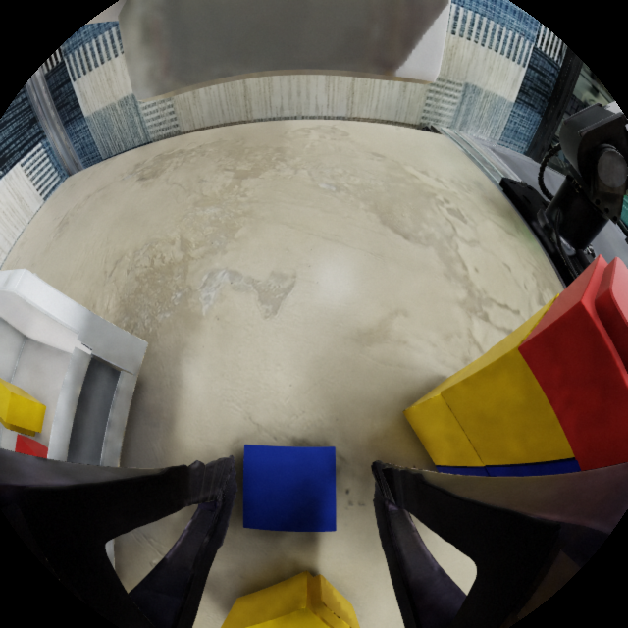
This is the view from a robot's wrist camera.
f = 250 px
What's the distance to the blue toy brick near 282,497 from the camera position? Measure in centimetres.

7.0

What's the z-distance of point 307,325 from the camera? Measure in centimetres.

13.0

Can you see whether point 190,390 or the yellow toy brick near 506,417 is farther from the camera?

point 190,390

